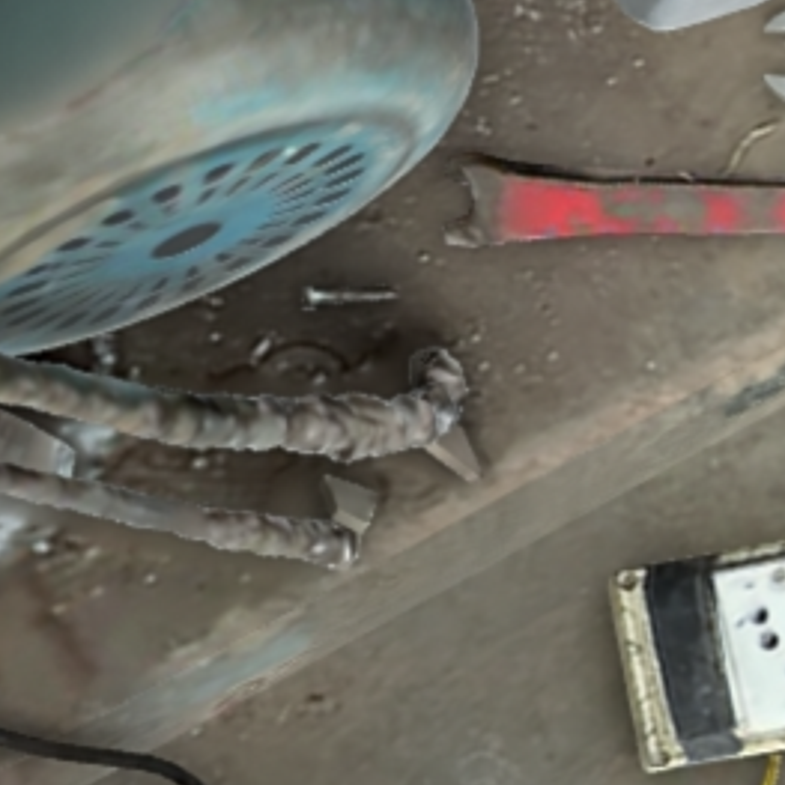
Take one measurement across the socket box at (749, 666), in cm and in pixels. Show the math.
Real size ≈ 7.2 cm
Opposite edges: (729, 552), (764, 751)
Size in pixels = √((764 - 729)² + (751 - 552)²) = 202 px
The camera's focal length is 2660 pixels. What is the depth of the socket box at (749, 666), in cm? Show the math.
Distance from the camera = focal length · real size / size in pixels = 2660 · 7.2 / 202 = 94.8 cm
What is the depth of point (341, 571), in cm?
95.4
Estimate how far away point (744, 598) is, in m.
0.96
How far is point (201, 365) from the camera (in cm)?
96.9
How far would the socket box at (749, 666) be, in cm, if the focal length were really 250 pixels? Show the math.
Distance from the camera = focal length · real size / size in pixels = 250 · 7.2 / 202 = 8.9 cm
